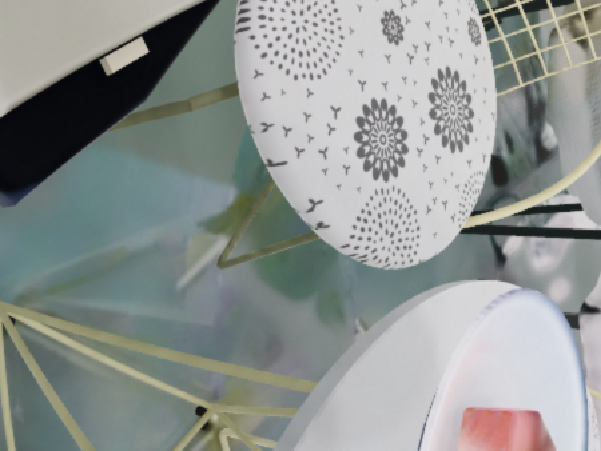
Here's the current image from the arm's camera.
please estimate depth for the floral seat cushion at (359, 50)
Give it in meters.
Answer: 0.593 m
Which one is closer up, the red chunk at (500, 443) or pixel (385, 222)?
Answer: the red chunk at (500, 443)
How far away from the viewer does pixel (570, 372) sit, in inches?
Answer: 10.9 in
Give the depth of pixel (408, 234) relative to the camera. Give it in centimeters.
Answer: 64.6 cm
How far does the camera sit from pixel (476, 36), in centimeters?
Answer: 76.3 cm
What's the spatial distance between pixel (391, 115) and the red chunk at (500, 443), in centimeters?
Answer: 46.6 cm
